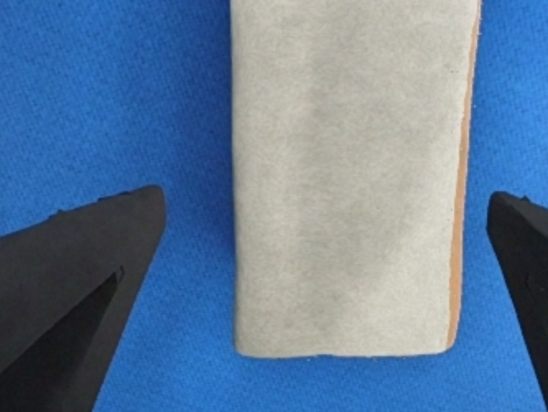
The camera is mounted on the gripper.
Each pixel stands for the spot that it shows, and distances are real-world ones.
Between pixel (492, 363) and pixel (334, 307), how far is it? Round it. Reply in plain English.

Approximately 8cm.

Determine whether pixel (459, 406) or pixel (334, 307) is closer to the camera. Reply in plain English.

Pixel (334, 307) sits closer.

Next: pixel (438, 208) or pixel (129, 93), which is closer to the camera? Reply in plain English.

Pixel (438, 208) is nearer.

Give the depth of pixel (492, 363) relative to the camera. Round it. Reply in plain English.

Depth: 25cm.

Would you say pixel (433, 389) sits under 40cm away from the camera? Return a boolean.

true

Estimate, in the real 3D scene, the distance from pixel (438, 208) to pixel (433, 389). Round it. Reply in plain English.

Somewhere around 9cm.

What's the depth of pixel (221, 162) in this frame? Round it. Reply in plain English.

It's about 23cm away.

